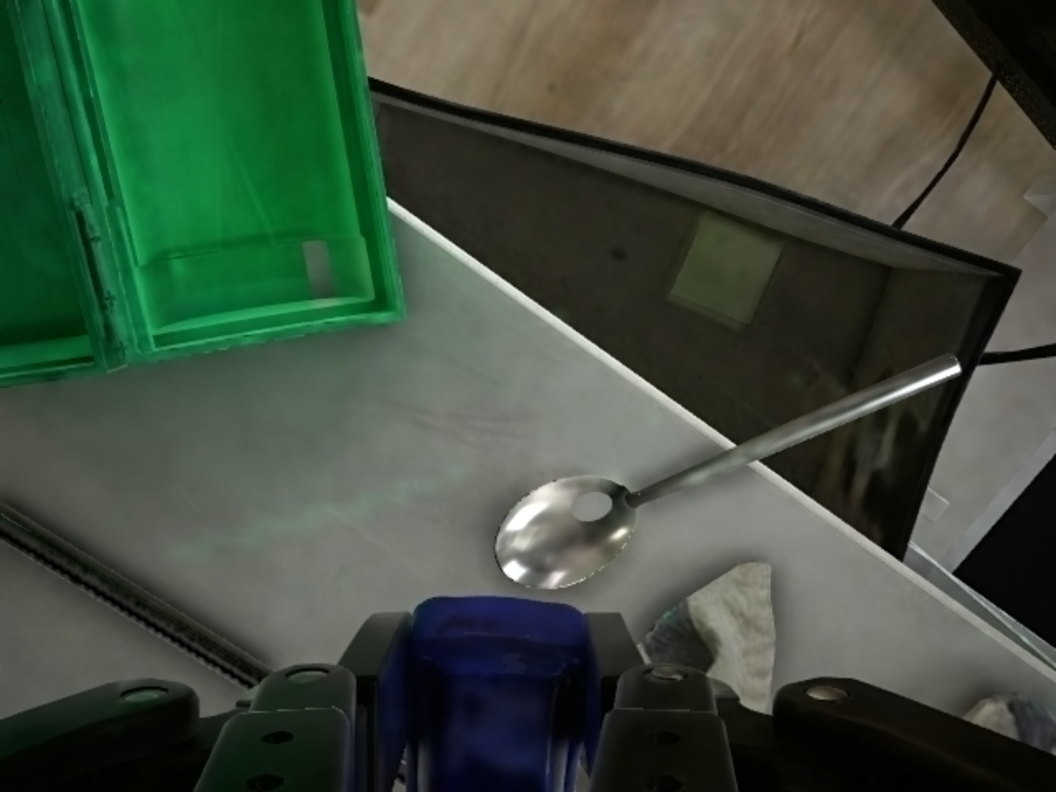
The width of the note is 4.8 centimeters.
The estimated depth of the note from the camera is 46.0 centimeters.
